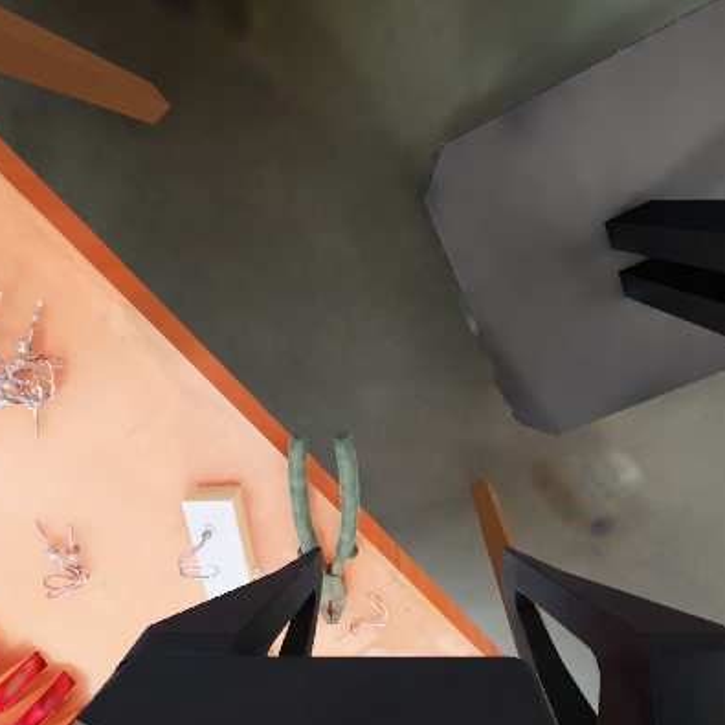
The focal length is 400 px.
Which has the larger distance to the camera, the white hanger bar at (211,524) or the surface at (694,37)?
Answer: the surface at (694,37)
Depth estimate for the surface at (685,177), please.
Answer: 61.8 cm
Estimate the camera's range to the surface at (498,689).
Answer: 6.1 cm
